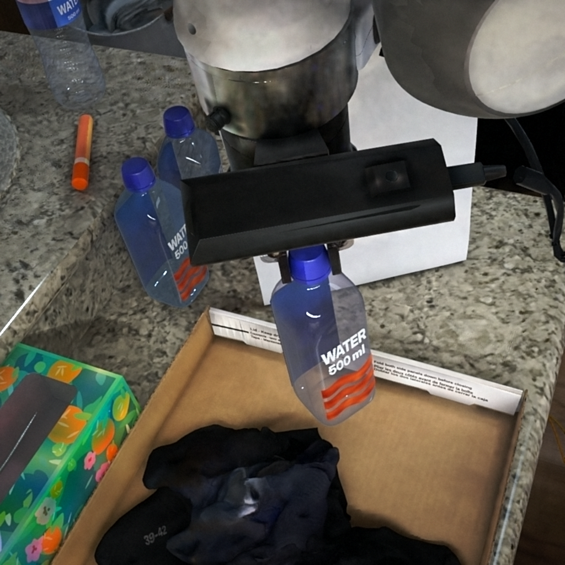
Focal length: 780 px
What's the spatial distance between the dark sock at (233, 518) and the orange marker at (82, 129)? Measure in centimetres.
47.9 cm.

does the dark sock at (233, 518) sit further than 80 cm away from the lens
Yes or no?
No.

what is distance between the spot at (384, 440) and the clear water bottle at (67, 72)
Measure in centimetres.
54.0 cm.

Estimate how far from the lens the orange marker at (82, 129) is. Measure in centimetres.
87.2 cm.

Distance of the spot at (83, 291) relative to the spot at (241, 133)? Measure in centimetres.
47.2 cm.

